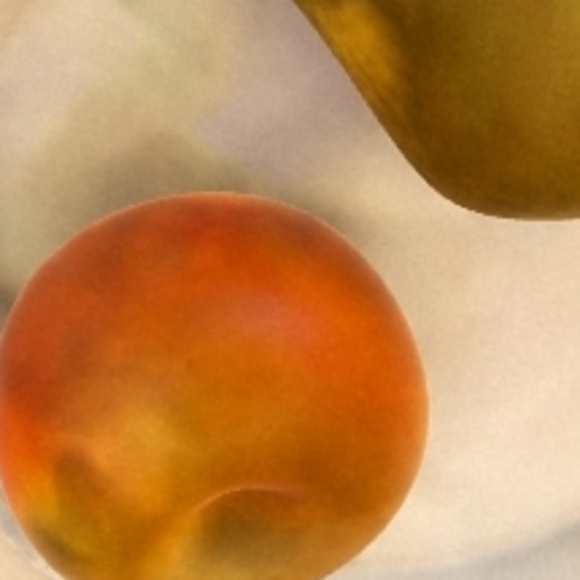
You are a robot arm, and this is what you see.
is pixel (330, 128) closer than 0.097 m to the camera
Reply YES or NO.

NO.

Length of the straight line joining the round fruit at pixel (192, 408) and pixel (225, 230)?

About 0.030 m.

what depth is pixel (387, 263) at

About 0.214 m.

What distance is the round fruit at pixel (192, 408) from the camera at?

About 0.146 m.

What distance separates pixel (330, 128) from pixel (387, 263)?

About 0.031 m.

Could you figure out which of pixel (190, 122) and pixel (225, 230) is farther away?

Pixel (190, 122).

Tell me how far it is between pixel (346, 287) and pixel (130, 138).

About 0.064 m.

